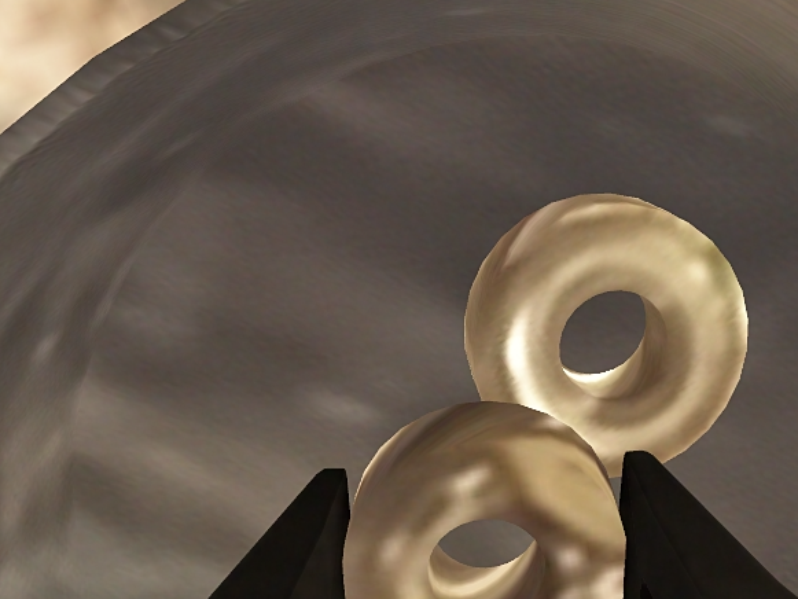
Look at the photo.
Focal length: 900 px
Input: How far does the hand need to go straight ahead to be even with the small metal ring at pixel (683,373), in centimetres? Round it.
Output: 2 centimetres along the approach axis.
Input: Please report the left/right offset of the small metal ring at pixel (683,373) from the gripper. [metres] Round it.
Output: Best guess: 0.03 metres to the right.
